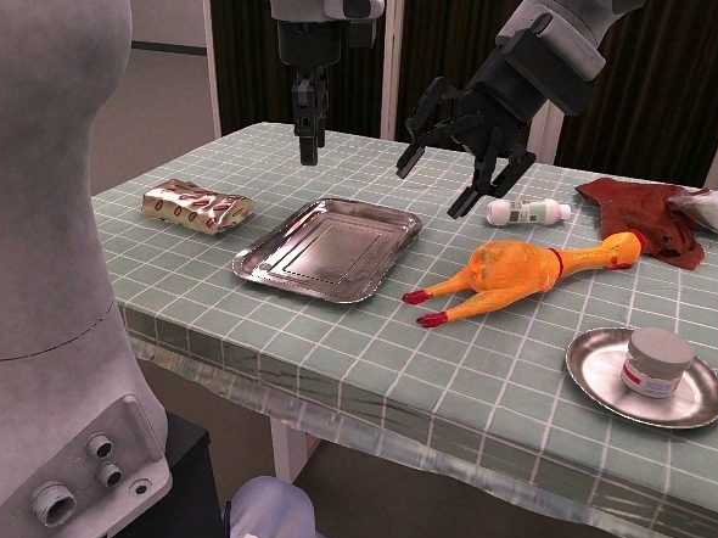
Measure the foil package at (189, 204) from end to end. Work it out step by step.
Physical size: about 15.7 cm
Edges: (145, 193), (243, 219)
Size in pixels = sqrt((243 - 145)^2 + (219 - 193)^2) = 101 px
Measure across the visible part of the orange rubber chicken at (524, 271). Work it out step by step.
Physical size: about 6.3 cm
Edges: (515, 241), (531, 293)
Size in pixels = sqrt((531 - 515)^2 + (293 - 241)^2) = 54 px
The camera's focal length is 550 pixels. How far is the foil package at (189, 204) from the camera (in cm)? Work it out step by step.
Distance = focal length * physical size / size in pixels = 550 * 15.7 / 101 = 85.5 cm
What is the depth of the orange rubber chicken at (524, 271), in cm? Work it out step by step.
Distance = focal length * physical size / size in pixels = 550 * 6.3 / 54 = 64.2 cm
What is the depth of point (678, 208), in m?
0.828
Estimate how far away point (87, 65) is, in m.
0.235
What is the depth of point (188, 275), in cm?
70.3
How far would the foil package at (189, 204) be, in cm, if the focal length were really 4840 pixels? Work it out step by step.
Distance = focal length * physical size / size in pixels = 4840 * 15.7 / 101 = 752.4 cm
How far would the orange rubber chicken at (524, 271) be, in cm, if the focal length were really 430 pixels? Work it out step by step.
Distance = focal length * physical size / size in pixels = 430 * 6.3 / 54 = 50.2 cm
